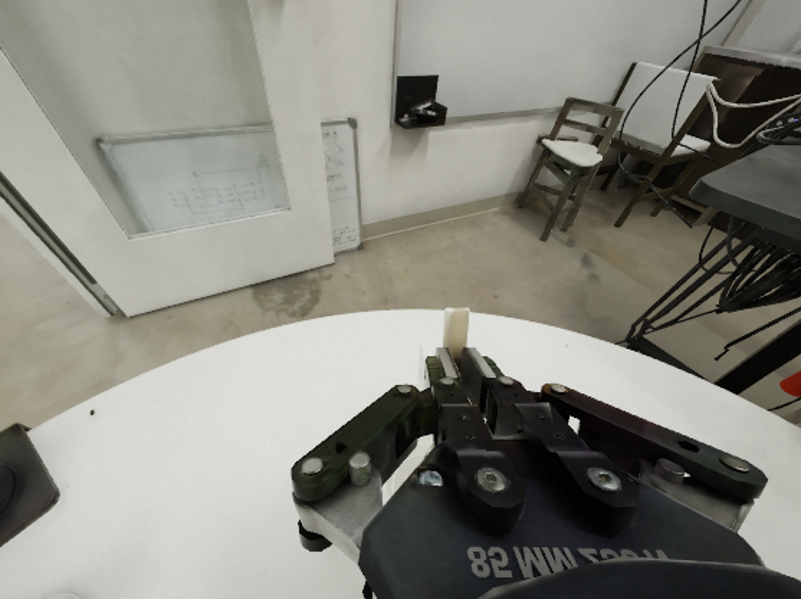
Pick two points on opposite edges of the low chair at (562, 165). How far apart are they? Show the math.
True span ≈ 33.4 cm
Endpoints: (540, 155), (592, 179)
Span in the image = √((592 - 540)² + (179 - 155)²) = 57 px
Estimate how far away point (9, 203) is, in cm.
88.8
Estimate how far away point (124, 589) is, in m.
0.18
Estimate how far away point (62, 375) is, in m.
1.06
